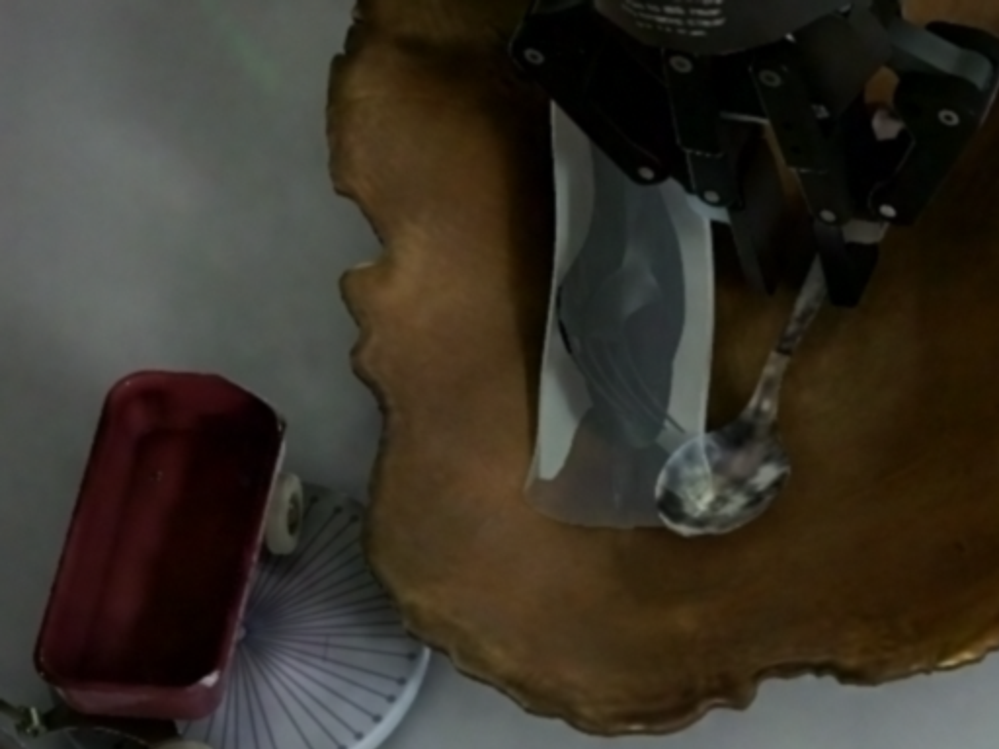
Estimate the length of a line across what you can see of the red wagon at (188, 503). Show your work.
Physical span ≈ 10.2 cm
Opposite edges: (110, 731), (232, 380)
Span in the image = √((232 - 110)² + (731 - 380)²) = 372 px
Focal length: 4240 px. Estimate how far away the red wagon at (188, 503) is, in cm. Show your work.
Depth = focal length × physical span / span in the image = 4240 × 10.2 / 372 = 116.3 cm
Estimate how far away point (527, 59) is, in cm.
112.0
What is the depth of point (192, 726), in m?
1.11
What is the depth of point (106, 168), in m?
1.24
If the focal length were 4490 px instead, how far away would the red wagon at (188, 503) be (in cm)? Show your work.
Depth = focal length × physical span / span in the image = 4490 × 10.2 / 372 = 123.1 cm
